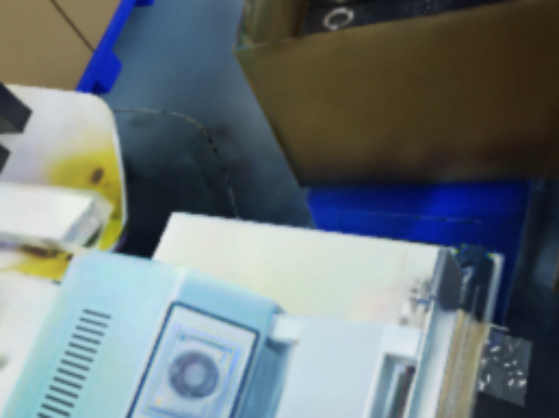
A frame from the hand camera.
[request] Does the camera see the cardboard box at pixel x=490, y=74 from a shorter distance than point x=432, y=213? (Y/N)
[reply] Y
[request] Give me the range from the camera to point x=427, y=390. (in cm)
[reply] 24.1 centimetres
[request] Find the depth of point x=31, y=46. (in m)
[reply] 1.564 metres
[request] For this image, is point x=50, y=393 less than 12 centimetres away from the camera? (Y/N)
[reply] N
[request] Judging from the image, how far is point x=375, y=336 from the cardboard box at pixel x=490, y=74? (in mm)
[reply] 325 millimetres
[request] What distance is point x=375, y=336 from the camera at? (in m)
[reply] 0.257 metres
